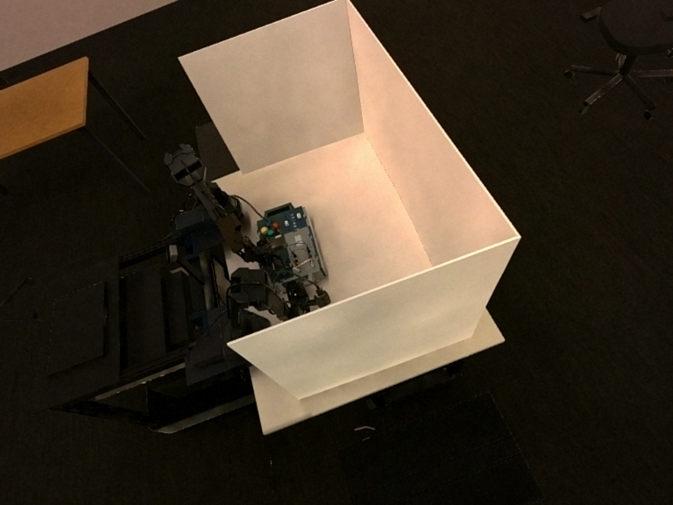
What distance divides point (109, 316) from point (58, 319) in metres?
0.212

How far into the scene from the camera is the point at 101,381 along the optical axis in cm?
135.2

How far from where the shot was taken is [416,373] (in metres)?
1.260

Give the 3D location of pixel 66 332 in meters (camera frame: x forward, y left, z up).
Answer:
(1.465, 1.024, -0.304)

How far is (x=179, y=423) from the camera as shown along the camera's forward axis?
1899mm

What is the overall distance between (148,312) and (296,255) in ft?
2.091

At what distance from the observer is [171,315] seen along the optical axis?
154.8 centimetres

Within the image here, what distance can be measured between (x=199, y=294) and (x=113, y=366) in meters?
0.377

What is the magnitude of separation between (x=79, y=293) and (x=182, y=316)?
0.429 metres

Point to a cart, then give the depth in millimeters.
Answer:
[102, 324], 1449 millimeters

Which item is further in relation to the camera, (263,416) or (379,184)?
(379,184)

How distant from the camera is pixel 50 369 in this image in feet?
4.590

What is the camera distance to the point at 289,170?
1819mm

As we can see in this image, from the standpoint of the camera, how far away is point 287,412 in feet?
4.205

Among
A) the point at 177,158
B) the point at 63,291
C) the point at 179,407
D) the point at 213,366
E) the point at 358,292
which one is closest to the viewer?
the point at 177,158

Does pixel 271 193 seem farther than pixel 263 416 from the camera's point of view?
Yes

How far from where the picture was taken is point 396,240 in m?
1.519

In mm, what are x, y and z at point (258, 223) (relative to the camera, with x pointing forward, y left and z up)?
(1597, 324, 121)
